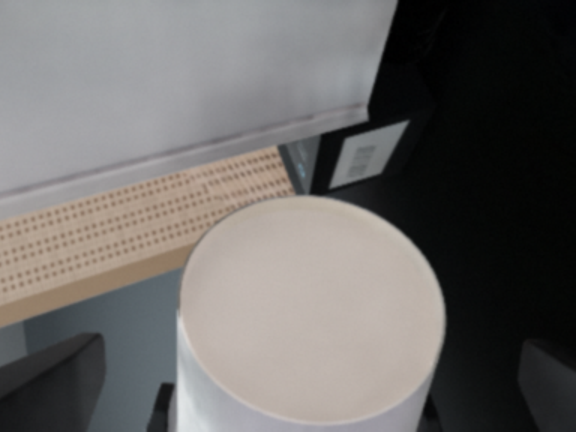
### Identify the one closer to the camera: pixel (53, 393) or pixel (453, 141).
The nearer one is pixel (53, 393).

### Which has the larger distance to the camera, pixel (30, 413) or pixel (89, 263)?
pixel (89, 263)

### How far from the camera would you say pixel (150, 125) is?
10.3 in, roughly.

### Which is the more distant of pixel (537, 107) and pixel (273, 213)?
Pixel (537, 107) sits farther back.

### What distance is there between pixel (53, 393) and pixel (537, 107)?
It comes to 10.2 in.

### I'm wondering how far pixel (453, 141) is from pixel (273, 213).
My estimate is 10.2 in.

